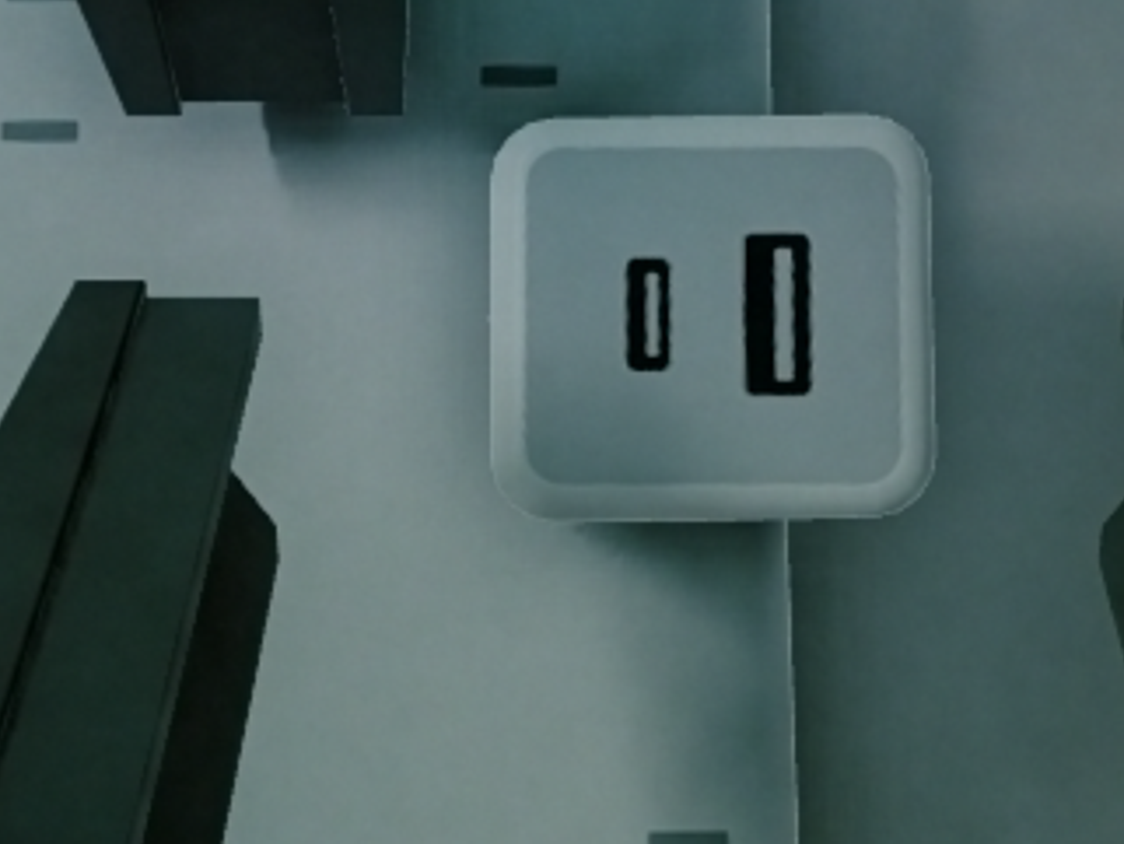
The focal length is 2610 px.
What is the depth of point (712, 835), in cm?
22.0
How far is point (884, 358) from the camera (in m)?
0.202
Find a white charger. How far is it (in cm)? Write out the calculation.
Location: (646, 348)
Edge pixels: (491, 318), (931, 318)
Apparent size = 931 - 491 = 440 px
True size: about 3.4 cm
Depth = focal length * true size / apparent size = 2610 * 3.4 / 440 = 20.2 cm
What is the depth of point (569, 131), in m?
0.205
